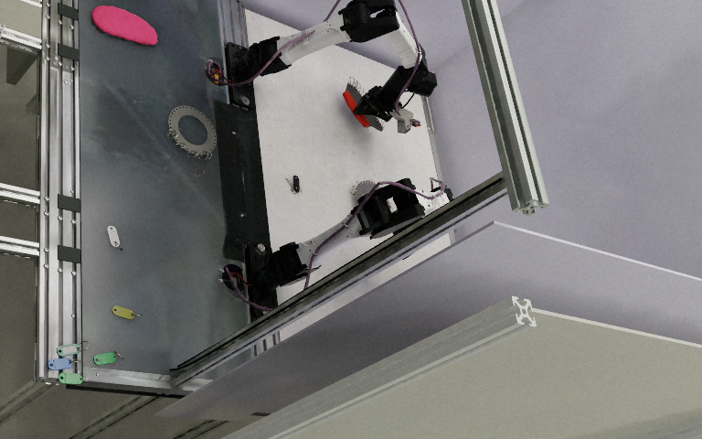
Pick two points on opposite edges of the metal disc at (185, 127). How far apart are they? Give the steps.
Actual size ≈ 13.9 cm
Opposite edges: (168, 118), (215, 144)
Apparent size = sqrt((215 - 168)^2 + (144 - 118)^2) = 54 px
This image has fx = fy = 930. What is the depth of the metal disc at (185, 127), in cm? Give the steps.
Distance from the camera = focal length * actual size / apparent size = 930 * 13.9 / 54 = 239.4 cm
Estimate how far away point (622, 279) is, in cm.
166.2
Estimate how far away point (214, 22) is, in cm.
257.1
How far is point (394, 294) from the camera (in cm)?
156.2
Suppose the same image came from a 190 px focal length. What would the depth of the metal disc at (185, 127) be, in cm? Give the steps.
Distance from the camera = focal length * actual size / apparent size = 190 * 13.9 / 54 = 48.9 cm
